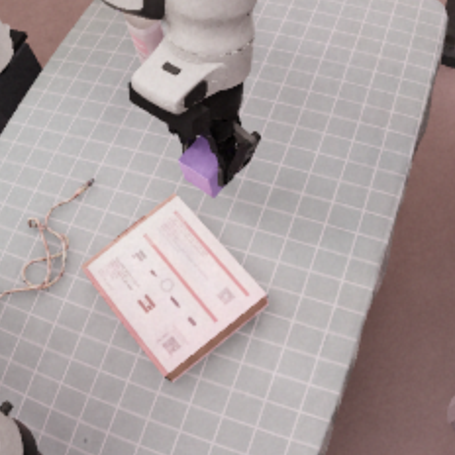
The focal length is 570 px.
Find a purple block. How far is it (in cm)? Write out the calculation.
Pixel: (202, 165)
Opposite edges: (190, 147), (215, 198)
Span in pixels = √((215 − 190)² + (198 − 147)²) = 57 px
Real span ≈ 7.3 cm
Distance = focal length × real span / span in pixels = 570 × 7.3 / 57 = 73.0 cm
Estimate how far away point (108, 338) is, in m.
0.787
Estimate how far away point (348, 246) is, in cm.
81.5
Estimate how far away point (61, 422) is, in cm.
74.5
